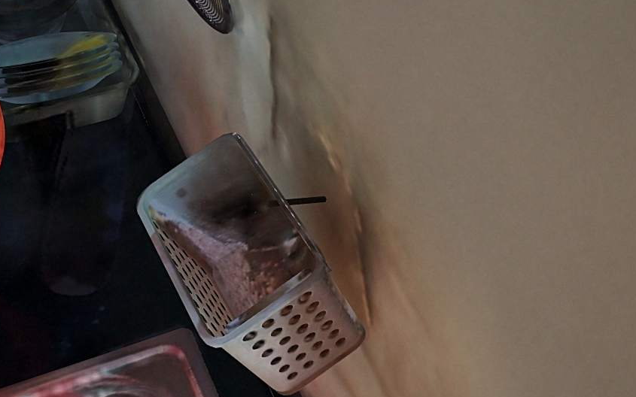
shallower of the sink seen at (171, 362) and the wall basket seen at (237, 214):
the wall basket
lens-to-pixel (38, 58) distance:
1172 millimeters
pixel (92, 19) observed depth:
1401 millimeters
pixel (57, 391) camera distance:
1051 millimeters
